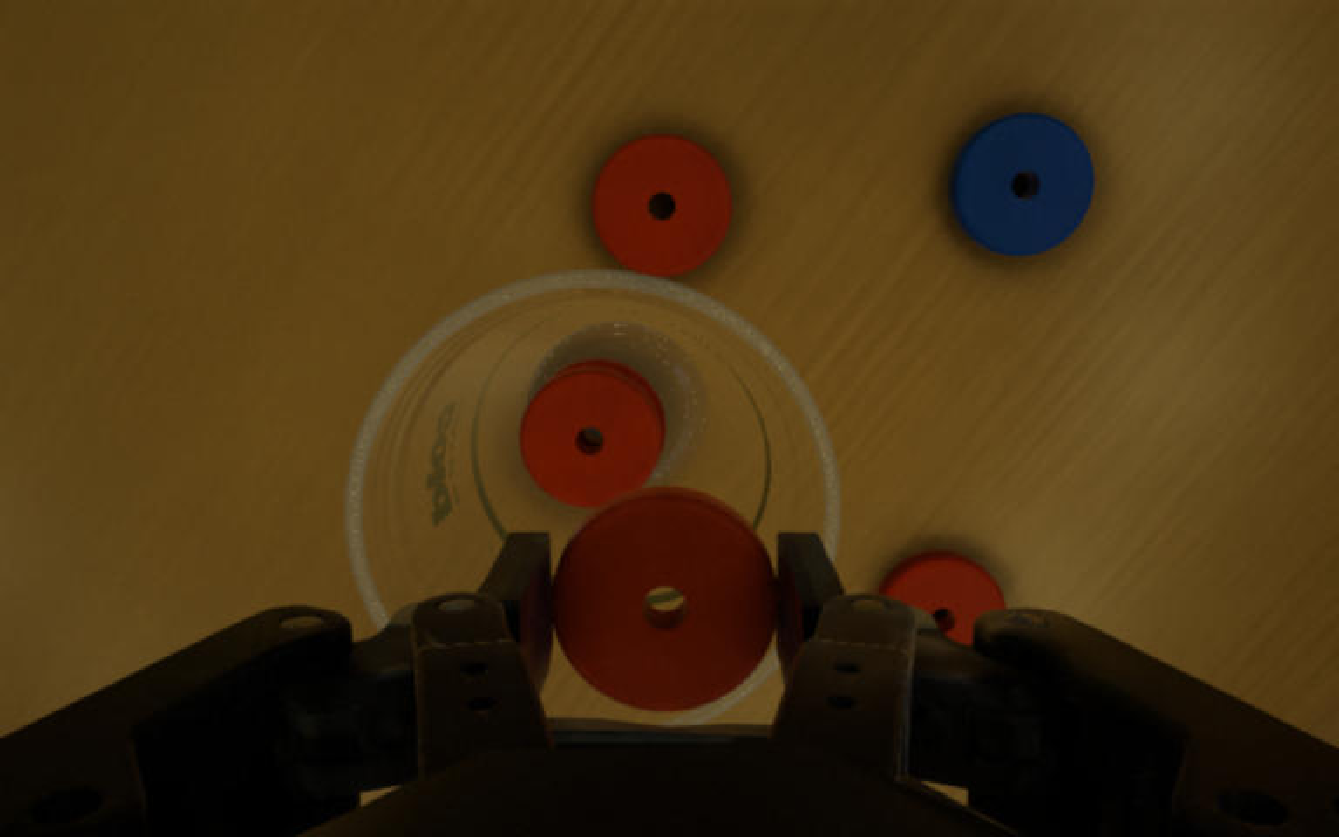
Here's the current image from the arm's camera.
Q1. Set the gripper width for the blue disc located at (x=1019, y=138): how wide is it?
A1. 0.038 m

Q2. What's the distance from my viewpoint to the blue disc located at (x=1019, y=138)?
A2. 0.299 m

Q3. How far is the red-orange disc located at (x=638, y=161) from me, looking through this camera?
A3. 0.298 m

